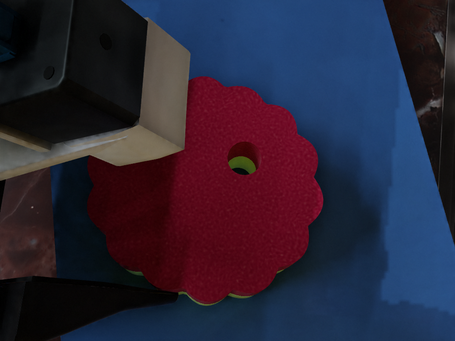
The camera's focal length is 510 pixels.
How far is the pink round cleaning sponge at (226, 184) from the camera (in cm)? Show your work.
True size ~ 9.8 cm
Edge pixels: (120, 265), (297, 131)
Apparent size = sqrt((297 - 120)**2 + (265 - 131)**2) = 222 px
Distance from the camera = focal length * true size / apparent size = 510 * 9.8 / 222 = 22.5 cm
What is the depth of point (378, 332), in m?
0.249
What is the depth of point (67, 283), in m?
0.180
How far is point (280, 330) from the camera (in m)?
0.246
